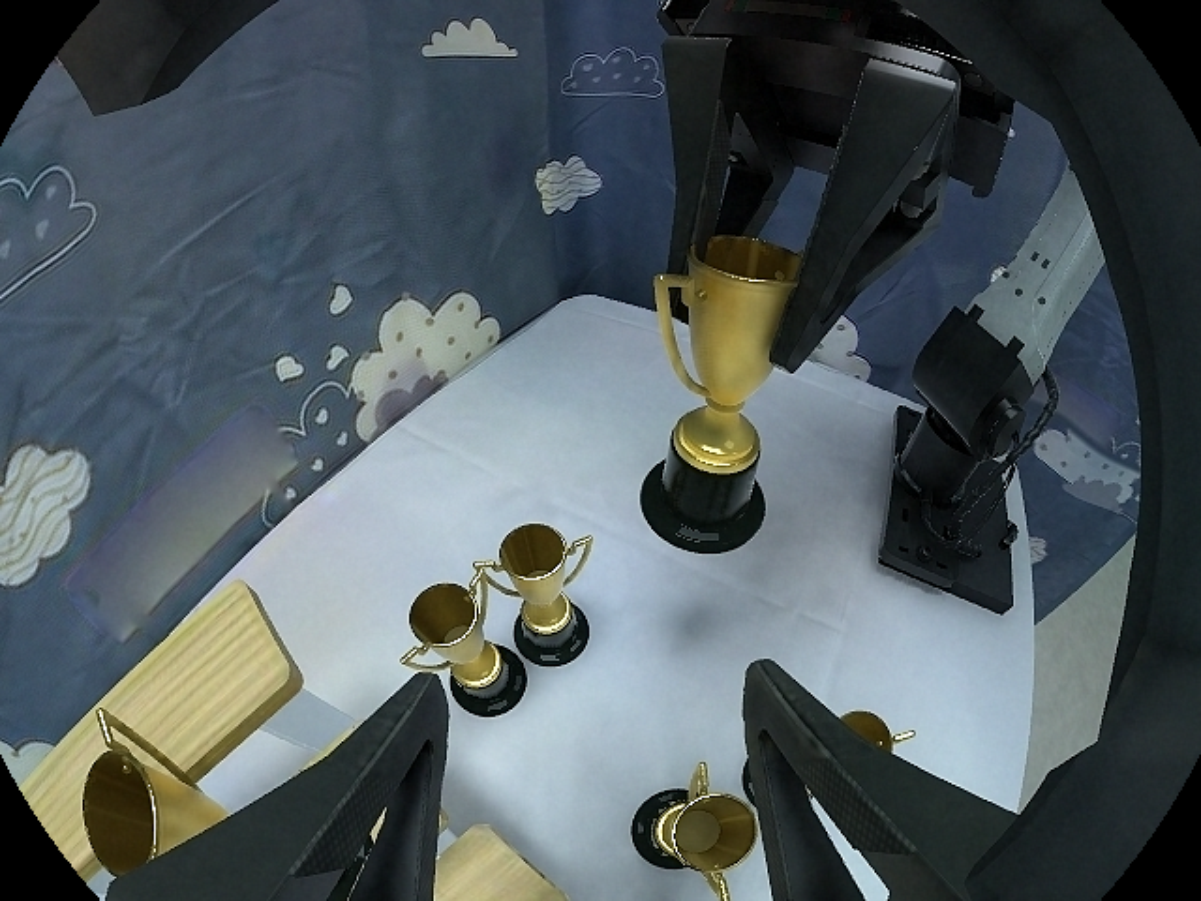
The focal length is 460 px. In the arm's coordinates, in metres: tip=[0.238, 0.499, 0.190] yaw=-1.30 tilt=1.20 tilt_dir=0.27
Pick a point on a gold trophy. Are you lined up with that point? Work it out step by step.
Gold trophy: pixel (685, 515)
Spot straight below the gripper: (598, 770)
Error right in the image ≈ 0.033 m
Error up in the image ≈ 0.066 m
Image right, in the arm's axes = (cos(yaw), sin(yaw)) = (cos(-1.30), sin(-1.30)) = (0.267, -0.964)
Image up, in the arm's axes = (-sin(yaw), cos(yaw)) = (0.964, 0.267)
Move = error right × image right + error up × image up = 0.033 × (0.267, -0.964) + 0.066 × (0.964, 0.267) = (0.072, -0.014) m
Target = tip + move = (0.238, 0.499) + (0.072, -0.014) = (0.310, 0.485) m
Length of the move = √(0.072² + (-0.014)²) = 0.073 m
Lined up (within 0.02 m)? 0.073 ≥ 0.02, so no
